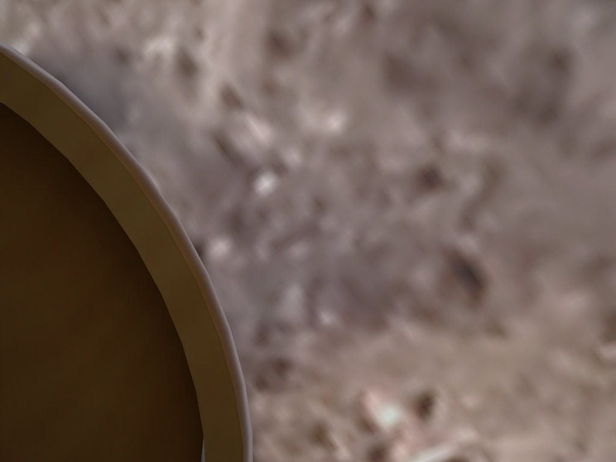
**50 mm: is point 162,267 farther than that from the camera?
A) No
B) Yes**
B

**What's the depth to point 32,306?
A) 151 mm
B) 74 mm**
A

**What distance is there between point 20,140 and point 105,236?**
26 mm

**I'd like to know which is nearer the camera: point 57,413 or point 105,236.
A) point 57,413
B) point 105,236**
B

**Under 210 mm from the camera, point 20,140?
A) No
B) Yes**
B

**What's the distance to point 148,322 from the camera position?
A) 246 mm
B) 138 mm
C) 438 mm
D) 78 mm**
B

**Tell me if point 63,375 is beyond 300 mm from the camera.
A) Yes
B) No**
B

